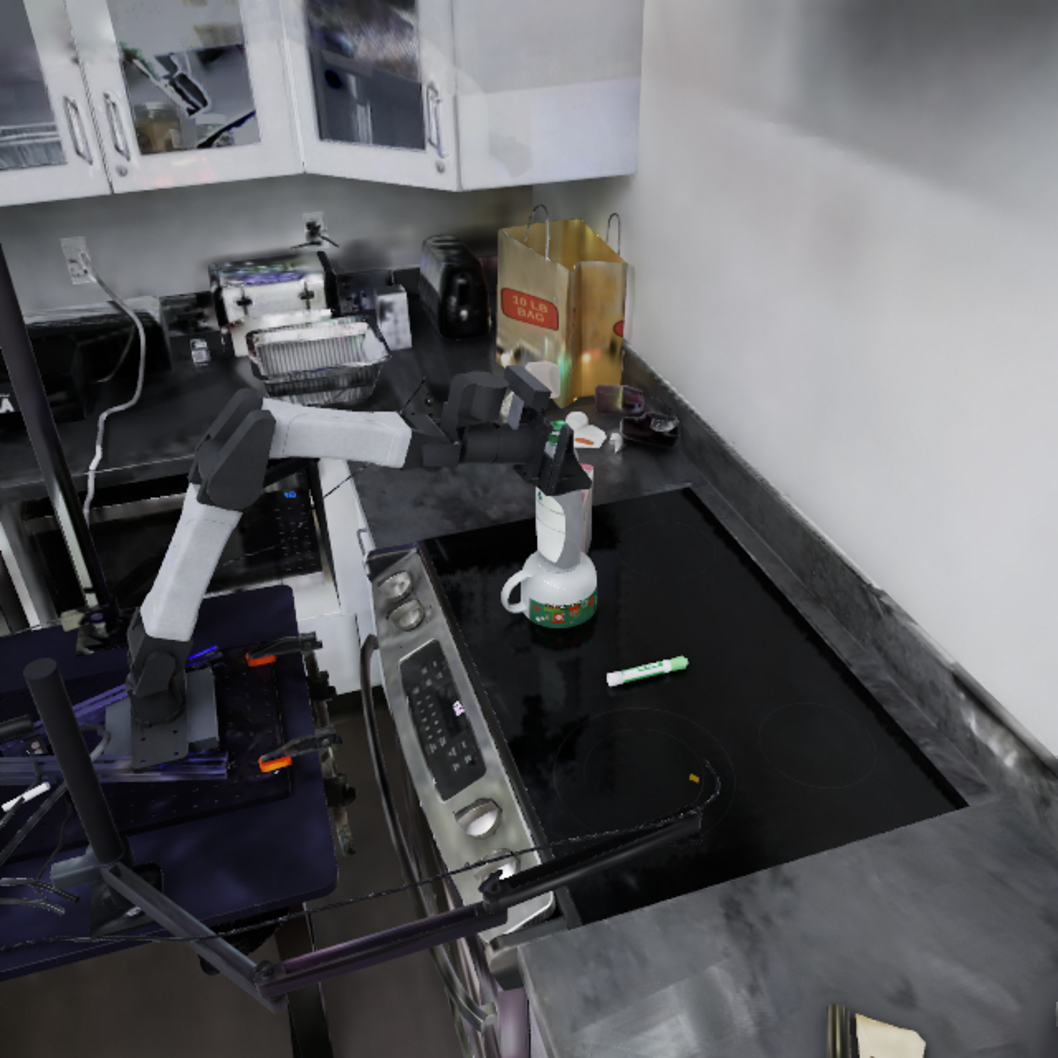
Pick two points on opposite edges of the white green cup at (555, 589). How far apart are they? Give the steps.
True span: about 14.4 cm
Edges: (502, 587), (596, 591)
Span in the image = sqrt((596 - 502)^2 + (591 - 587)^2) = 94 px
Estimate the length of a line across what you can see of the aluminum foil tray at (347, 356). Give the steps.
True span: about 29.7 cm
Edges: (252, 372), (391, 352)
Span in the image = sqrt((391 - 252)^2 + (372 - 352)^2) = 140 px
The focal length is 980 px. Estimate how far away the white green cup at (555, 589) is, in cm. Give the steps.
Depth = focal length * true span / span in the image = 980 * 14.4 / 94 = 150.1 cm
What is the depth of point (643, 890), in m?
1.121
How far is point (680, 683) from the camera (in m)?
1.399
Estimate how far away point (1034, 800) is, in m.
1.171
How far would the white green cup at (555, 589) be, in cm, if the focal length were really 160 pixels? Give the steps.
Depth = focal length * true span / span in the image = 160 * 14.4 / 94 = 24.5 cm
